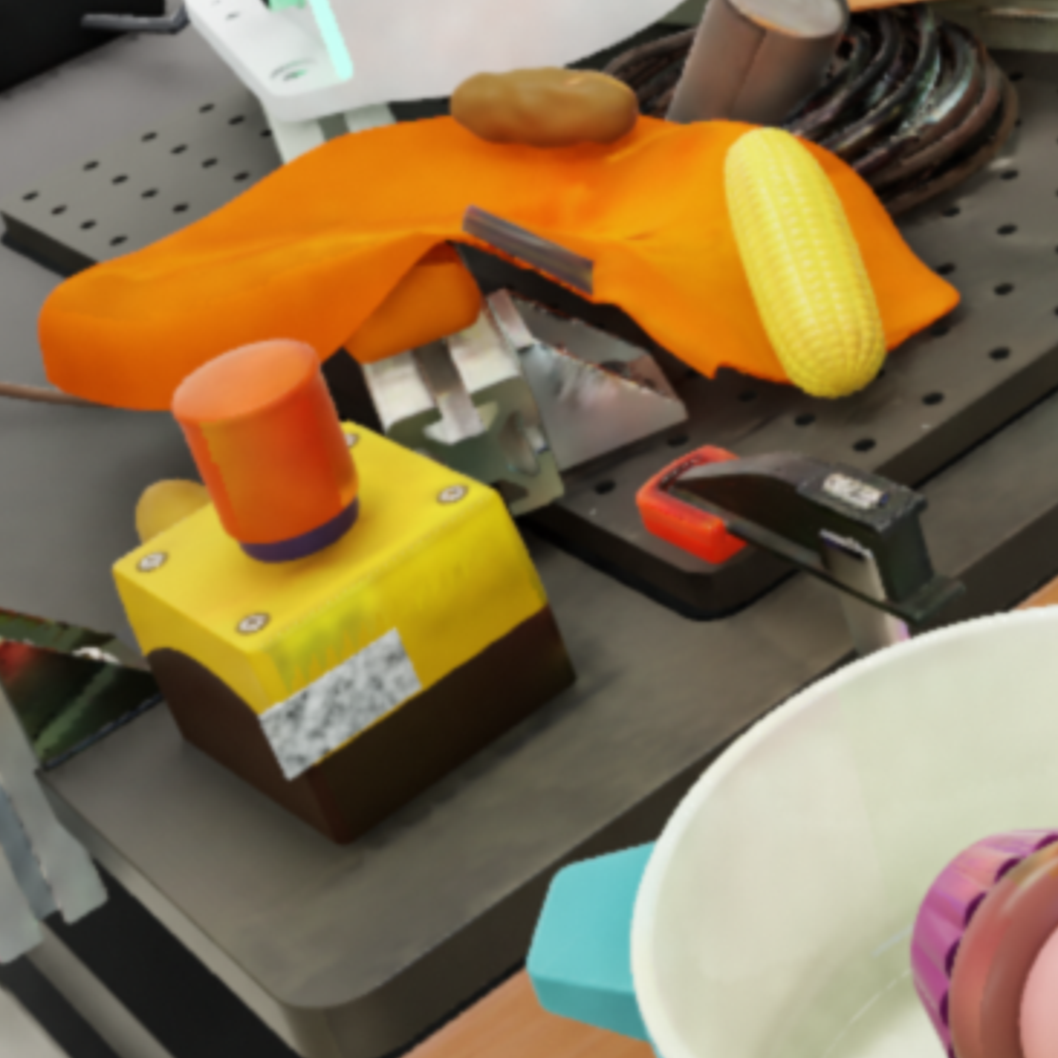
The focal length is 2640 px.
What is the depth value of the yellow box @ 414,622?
About 24.4 in
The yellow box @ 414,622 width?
About 3.8 in
